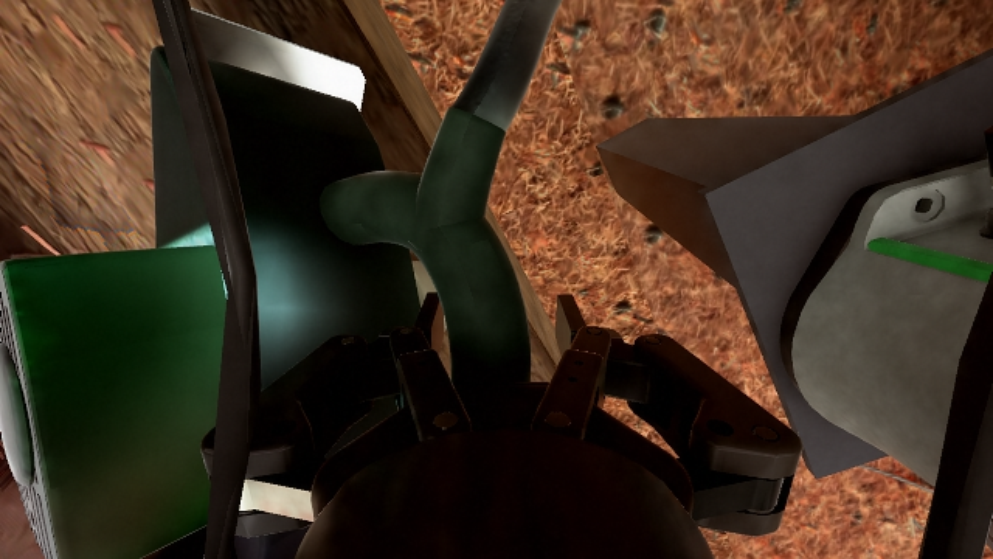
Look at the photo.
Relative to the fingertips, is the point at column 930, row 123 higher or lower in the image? In the image, the point at column 930, row 123 appears higher than the fingertips.
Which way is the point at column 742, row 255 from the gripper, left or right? That's right.
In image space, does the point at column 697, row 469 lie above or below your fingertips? The point at column 697, row 469 appears below the fingertips in the shot.
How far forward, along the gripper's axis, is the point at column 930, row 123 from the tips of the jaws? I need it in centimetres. That'd be 6.1 cm.
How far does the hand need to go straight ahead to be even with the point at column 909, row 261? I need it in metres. About 0.012 m along the axis.
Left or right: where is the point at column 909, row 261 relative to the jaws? For the point at column 909, row 261, it's right.
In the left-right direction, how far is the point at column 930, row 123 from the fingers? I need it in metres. Close to 0.226 m to the right.
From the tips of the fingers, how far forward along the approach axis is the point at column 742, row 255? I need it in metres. 0.065 m in the pointing direction.
